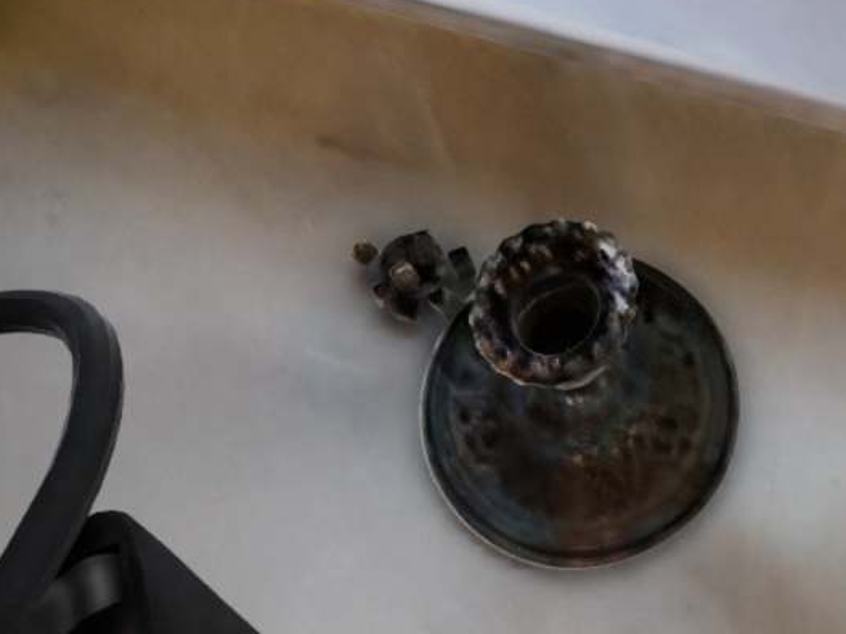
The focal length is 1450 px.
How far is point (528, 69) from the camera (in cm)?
46.9
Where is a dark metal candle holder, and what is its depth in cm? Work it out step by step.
Pixel: (551, 410)
Endpoints: (481, 537), (672, 279)
Apparent size = sqrt((672 - 481)**2 + (537 - 279)**2) = 321 px
True size ~ 9.6 cm
Distance from the camera = focal length * true size / apparent size = 1450 * 9.6 / 321 = 43.4 cm
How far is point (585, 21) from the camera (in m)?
0.395
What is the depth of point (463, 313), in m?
0.438
